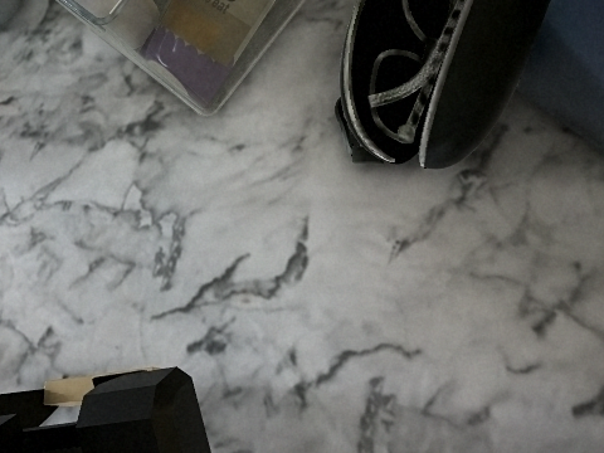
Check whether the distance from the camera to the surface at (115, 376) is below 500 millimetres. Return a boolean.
True
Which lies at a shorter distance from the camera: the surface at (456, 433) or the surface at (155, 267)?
The surface at (456, 433).
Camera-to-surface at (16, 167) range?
387 millimetres.
